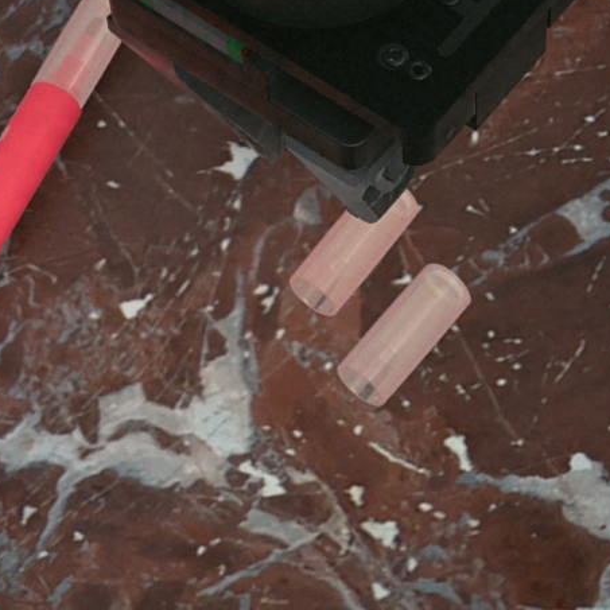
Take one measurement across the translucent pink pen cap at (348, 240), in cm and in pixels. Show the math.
Physical size ≈ 1.4 cm
Edges: (332, 227), (376, 264)
Size in pixels = √((376 − 332)² + (264 − 227)²) = 57 px
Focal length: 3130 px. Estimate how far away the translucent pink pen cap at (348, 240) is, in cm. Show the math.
Distance from the camera = focal length × physical size / size in pixels = 3130 × 1.4 / 57 = 76.9 cm
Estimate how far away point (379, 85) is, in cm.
64.8
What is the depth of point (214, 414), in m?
0.764
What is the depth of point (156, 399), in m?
0.767
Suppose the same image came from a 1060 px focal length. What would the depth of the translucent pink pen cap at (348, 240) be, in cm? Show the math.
Distance from the camera = focal length × physical size / size in pixels = 1060 × 1.4 / 57 = 26.0 cm
